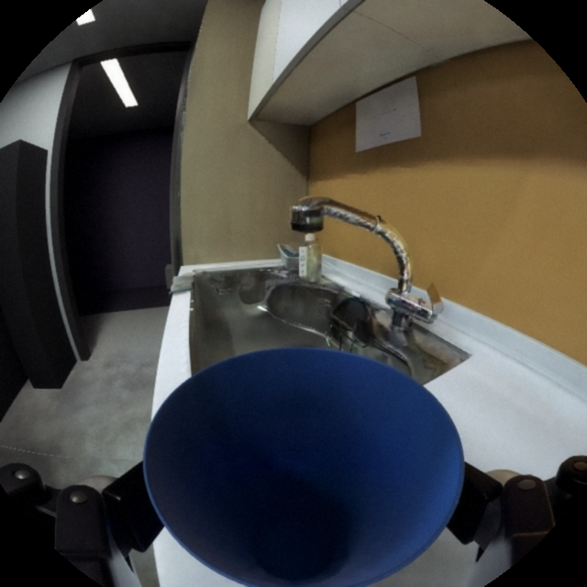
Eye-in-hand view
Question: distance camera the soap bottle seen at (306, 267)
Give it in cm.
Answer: 82.6 cm

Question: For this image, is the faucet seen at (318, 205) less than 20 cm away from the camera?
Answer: No

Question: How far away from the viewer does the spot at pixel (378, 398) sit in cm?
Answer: 8.7 cm

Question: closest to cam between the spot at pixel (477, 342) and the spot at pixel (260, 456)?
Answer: The spot at pixel (260, 456)

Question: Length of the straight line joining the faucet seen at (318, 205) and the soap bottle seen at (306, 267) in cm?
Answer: 44.5 cm

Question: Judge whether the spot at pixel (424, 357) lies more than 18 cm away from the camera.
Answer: Yes

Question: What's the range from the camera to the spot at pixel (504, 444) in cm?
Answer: 16.4 cm

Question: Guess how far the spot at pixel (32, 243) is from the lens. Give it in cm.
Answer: 90.9 cm

